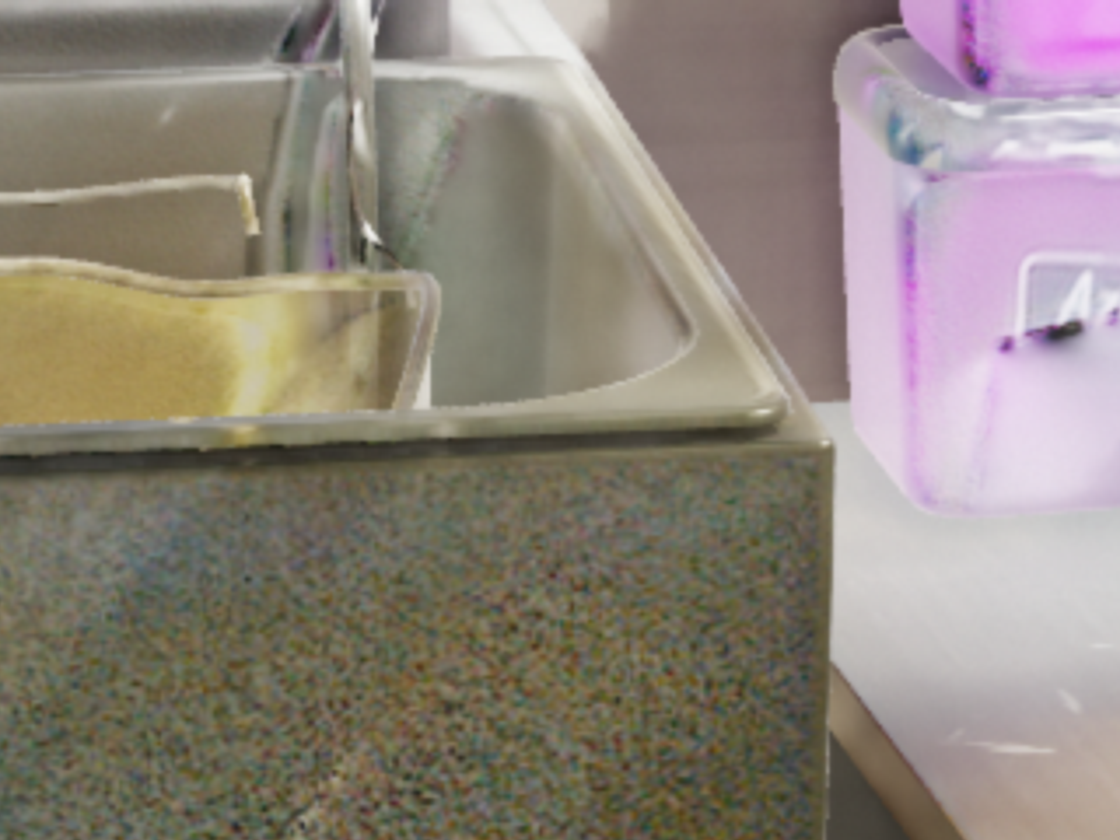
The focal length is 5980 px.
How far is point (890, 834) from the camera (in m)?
1.410
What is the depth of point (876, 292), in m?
1.579
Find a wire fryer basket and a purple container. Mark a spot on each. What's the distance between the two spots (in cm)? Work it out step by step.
Wire fryer basket: at (141, 348), depth ≈ 135.8 cm
Purple container: at (985, 306), depth ≈ 153.9 cm
Difference in the image plane ≈ 20.9 cm
Depth difference = 153.9 − 135.8 = 18.1 cm
Total distance = √(difference in the image plane² + depth difference²) = √(20.9² + 18.1²) = 27.6 cm
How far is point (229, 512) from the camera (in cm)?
111.3
